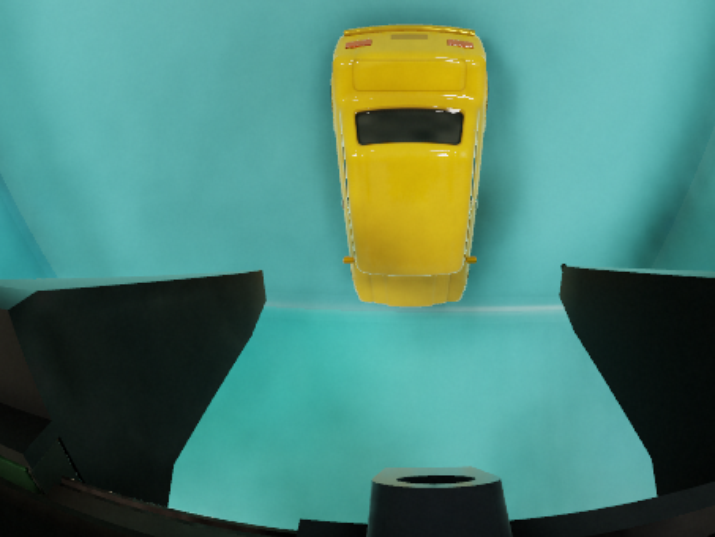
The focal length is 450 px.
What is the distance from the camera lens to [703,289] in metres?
0.057

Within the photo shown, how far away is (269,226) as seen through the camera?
181mm

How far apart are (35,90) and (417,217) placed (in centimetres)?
15.9

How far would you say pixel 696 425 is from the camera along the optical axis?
5.8 cm

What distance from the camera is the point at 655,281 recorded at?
70 mm

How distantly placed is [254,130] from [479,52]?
81 millimetres

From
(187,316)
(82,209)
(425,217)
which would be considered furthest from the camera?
(82,209)

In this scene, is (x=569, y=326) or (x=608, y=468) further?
(x=569, y=326)

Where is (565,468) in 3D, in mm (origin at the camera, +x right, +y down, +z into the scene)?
(80, 82, 156)

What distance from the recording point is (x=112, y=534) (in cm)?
4.5

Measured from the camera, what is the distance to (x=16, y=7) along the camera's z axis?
0.116 meters

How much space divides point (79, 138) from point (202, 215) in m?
0.063

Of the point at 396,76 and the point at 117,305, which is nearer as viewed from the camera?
the point at 117,305

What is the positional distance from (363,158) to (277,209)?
0.073 meters

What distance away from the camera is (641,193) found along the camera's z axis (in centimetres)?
15.1

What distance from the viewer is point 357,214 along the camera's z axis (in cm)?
12.2

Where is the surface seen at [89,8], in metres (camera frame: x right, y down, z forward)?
(-0.095, -0.083, 0.118)

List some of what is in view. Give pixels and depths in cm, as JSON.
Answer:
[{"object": "yellow toy car", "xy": [395, 195], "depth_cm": 11.5}]
